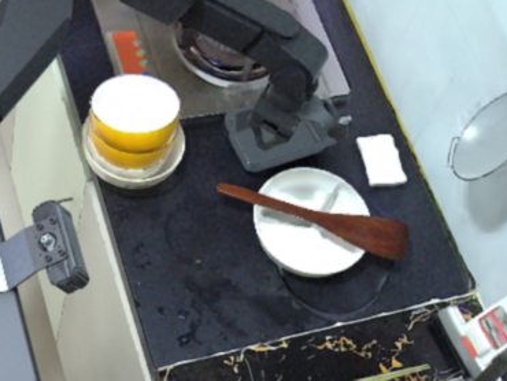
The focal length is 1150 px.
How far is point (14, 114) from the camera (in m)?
2.391
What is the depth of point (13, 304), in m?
1.165
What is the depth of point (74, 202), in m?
1.965
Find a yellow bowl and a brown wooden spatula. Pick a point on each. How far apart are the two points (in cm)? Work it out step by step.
Yellow bowl: pixel (124, 124), depth ≈ 178.0 cm
Brown wooden spatula: pixel (381, 235), depth ≈ 184.5 cm
Gap across the image ≈ 43.9 cm
Depth gap = 184.5 - 178.0 = 6.5 cm
Distance = √(gap across the image² + depth gap²) = √(43.9² + 6.5²) = 44.4 cm
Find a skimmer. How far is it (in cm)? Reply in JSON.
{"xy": [483, 150], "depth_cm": 172.2}
